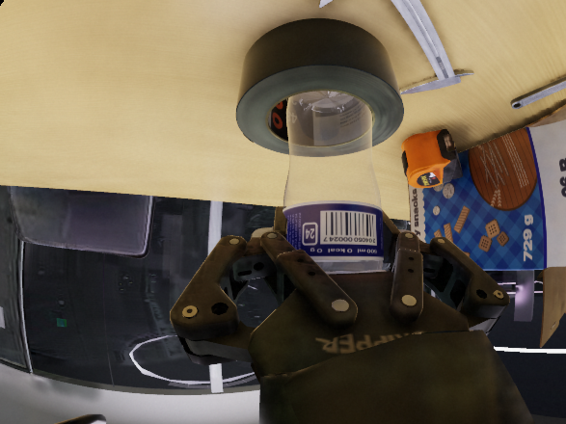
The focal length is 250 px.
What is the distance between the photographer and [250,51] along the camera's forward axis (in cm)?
15.3

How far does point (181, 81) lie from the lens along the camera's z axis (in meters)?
0.188

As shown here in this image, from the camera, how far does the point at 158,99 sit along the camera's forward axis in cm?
21.0

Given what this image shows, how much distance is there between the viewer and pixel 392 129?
178mm

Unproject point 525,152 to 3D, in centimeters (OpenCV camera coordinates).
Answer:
(27.7, -7.1, 18.0)

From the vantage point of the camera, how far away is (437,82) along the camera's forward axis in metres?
0.167

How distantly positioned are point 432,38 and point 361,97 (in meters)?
0.074

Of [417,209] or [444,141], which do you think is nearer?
[444,141]

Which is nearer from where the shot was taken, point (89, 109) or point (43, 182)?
point (89, 109)

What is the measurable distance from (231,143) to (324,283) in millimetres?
268

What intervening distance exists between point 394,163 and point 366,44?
0.265 m

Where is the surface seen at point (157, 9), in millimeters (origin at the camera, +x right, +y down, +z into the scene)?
(-83, -134, 110)

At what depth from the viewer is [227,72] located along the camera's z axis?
18.3 centimetres

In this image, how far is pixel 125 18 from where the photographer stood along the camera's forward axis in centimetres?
11.0

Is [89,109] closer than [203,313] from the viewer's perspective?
No

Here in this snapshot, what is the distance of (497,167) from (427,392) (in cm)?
32.0

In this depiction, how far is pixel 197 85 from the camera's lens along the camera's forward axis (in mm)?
196
